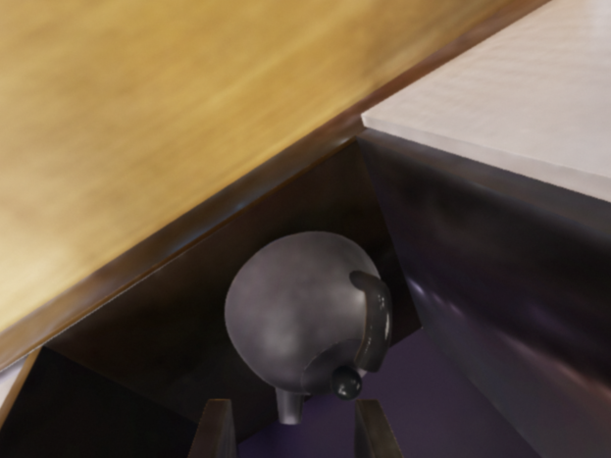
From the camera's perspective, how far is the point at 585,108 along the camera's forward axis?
0.403 feet

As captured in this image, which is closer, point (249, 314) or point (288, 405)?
point (249, 314)

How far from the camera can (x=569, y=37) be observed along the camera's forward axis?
17.3cm

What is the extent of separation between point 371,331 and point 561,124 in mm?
124

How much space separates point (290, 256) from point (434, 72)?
171 mm

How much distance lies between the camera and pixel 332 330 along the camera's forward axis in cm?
17.0

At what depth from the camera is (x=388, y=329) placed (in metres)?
0.162

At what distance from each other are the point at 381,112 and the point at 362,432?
18.6 centimetres

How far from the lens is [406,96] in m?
0.204

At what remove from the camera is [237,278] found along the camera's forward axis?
19.6 cm

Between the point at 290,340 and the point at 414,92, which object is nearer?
the point at 290,340

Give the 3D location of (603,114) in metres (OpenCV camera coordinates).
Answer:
(0.111, -0.043, 0.116)

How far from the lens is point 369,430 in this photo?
0.077 metres

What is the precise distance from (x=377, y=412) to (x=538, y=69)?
0.613ft

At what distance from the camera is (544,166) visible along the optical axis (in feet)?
0.363

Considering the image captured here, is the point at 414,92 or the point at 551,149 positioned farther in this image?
the point at 414,92

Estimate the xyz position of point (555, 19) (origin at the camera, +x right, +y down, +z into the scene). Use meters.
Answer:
(0.161, -0.136, 0.200)
